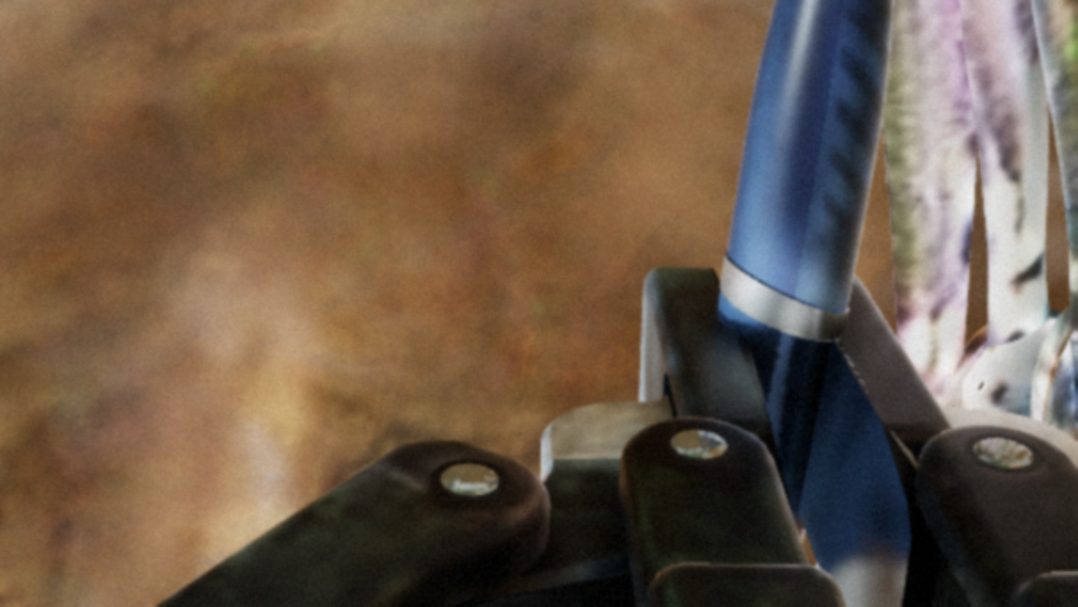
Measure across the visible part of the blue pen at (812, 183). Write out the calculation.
Physical span ≈ 1.1 cm
Endpoints: (740, 170), (869, 193)
Span in pixels = √((869 − 740)² + (193 − 170)²) = 131 px
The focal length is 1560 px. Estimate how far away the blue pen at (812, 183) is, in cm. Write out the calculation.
Depth = focal length × physical span ÷ span in pixels = 1560 × 1.1 ÷ 131 = 13.1 cm
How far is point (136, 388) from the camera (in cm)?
20.0
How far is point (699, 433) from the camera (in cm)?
12.2
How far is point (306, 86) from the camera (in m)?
0.188
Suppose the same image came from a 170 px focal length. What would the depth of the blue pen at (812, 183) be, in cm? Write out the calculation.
Depth = focal length × physical span ÷ span in pixels = 170 × 1.1 ÷ 131 = 1.4 cm
